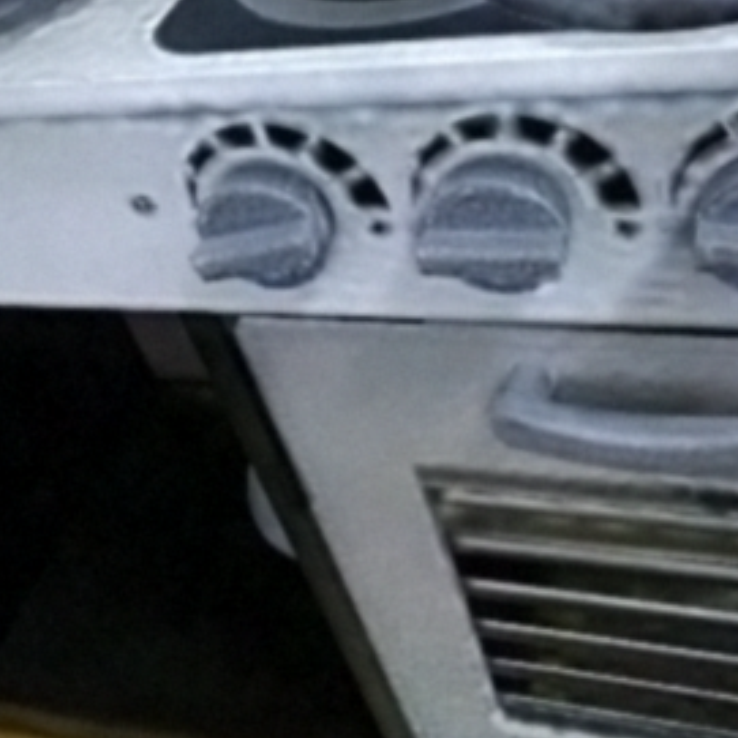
the point at <608, 720> z-depth: 52.1 centimetres.
the hob knob near <475, 213> z-depth: 27.9 centimetres.
the point at <431, 679> z-depth: 52.5 centimetres.
the point at <516, 336> z-depth: 33.8 centimetres.
